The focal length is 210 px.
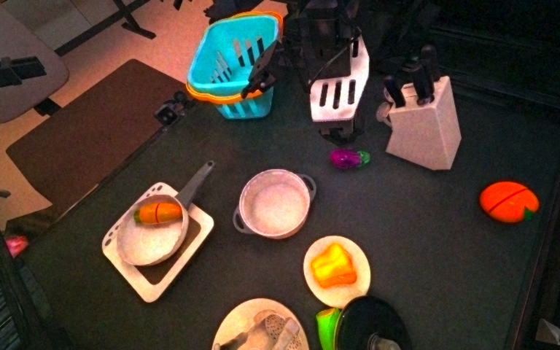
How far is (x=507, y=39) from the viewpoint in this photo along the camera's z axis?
0.492 m

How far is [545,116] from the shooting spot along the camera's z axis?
0.409 meters

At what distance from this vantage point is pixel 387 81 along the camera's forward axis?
31.2 cm

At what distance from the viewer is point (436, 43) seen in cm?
55.1

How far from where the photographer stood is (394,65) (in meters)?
0.481

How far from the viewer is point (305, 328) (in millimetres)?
308

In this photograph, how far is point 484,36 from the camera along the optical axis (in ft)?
1.674

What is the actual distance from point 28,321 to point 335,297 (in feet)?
1.651

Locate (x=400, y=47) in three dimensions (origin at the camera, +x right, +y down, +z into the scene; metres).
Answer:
(0.277, -0.292, 0.492)

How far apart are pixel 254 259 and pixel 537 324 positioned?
1.233ft

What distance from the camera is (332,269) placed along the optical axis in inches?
12.33

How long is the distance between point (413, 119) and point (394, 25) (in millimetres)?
277

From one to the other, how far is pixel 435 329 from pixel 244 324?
10.24 inches

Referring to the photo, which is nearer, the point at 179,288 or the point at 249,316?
the point at 249,316

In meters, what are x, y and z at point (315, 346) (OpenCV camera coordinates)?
(0.049, 0.237, 0.296)

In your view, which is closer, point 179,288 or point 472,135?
point 179,288

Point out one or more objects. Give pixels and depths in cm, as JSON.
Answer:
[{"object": "teal basket", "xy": [196, 78], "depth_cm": 44.6}, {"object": "white pot", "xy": [284, 198], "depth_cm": 40.6}, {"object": "white pan", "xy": [141, 248], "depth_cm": 36.6}, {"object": "purple eggplant", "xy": [342, 161], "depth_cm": 39.4}, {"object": "kitchen utensil", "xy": [286, 333], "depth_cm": 23.2}]

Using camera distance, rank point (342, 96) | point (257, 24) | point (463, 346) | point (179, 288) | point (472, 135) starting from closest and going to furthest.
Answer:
point (342, 96), point (463, 346), point (179, 288), point (472, 135), point (257, 24)
